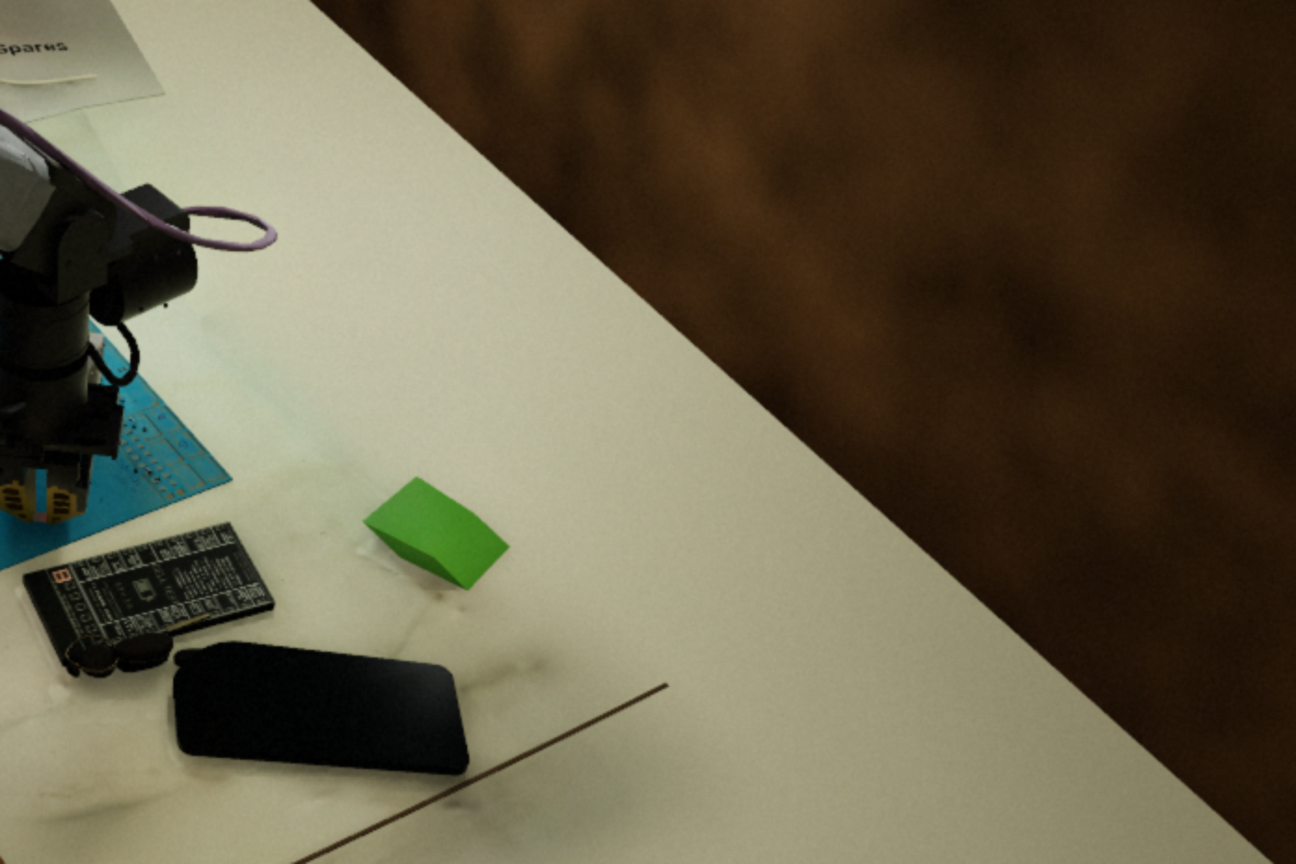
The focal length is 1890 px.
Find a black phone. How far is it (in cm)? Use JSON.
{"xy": [319, 710], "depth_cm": 116.9}
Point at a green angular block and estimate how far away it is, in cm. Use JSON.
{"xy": [442, 535], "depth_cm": 128.5}
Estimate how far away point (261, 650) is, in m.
1.194
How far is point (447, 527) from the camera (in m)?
1.290
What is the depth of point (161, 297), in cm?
116.2
